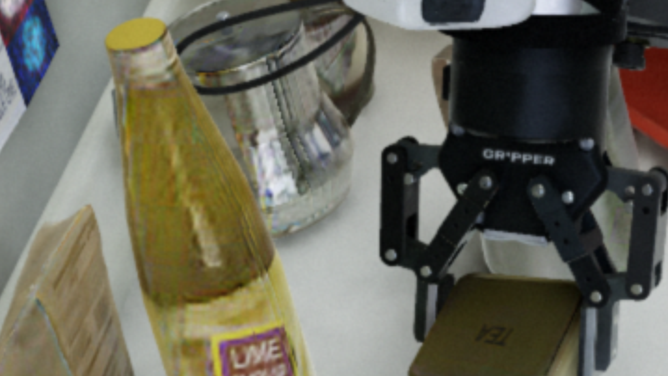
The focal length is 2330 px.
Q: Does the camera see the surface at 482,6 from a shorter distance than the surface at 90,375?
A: yes
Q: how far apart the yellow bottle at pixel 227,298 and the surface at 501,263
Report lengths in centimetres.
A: 23
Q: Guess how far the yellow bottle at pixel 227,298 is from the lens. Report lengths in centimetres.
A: 117
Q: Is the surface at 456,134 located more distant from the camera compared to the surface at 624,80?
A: no
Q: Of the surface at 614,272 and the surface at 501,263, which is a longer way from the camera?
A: surface at 501,263
